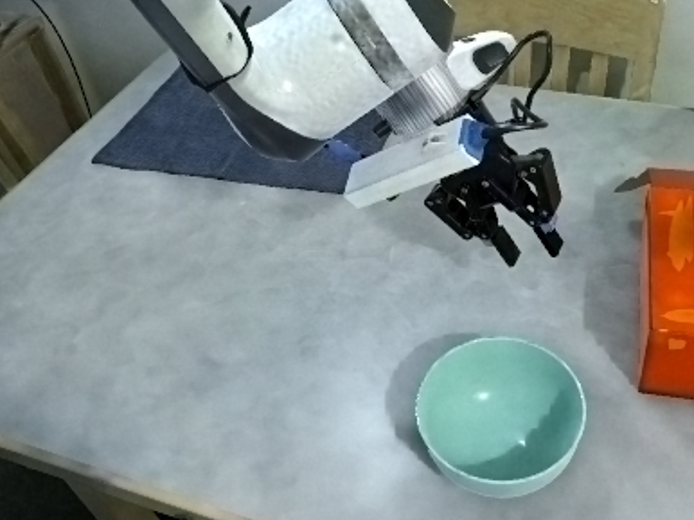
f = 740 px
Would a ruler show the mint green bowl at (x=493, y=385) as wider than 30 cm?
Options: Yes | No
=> No
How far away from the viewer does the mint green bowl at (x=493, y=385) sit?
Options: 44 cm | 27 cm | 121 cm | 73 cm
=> 73 cm
